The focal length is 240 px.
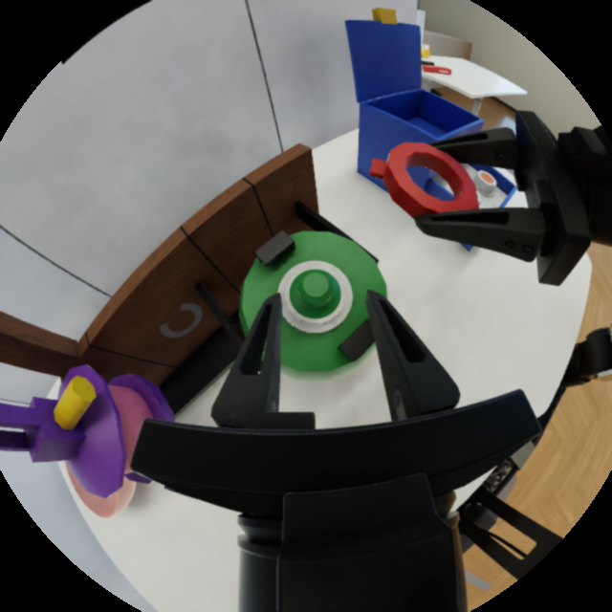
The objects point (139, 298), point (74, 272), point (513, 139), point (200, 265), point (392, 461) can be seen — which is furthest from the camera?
point (74, 272)

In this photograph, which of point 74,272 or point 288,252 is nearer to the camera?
point 288,252

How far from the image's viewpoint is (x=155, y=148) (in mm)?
219

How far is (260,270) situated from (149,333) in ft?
0.43

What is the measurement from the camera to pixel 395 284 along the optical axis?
284 mm

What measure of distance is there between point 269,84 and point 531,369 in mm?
549

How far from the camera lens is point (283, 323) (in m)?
0.15

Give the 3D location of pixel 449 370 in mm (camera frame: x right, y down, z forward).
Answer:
(170, 76, 240)

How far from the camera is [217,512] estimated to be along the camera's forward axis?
20.9 centimetres

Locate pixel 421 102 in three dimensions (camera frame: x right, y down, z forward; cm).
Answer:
(20.2, -35.6, 27.6)

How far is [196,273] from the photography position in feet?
0.63

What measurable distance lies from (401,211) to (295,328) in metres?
0.28

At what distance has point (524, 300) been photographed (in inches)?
9.87

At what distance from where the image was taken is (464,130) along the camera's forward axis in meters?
0.20

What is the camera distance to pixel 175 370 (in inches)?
10.48

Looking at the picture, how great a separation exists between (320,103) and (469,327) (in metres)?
0.43

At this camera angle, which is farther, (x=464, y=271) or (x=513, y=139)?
(x=464, y=271)
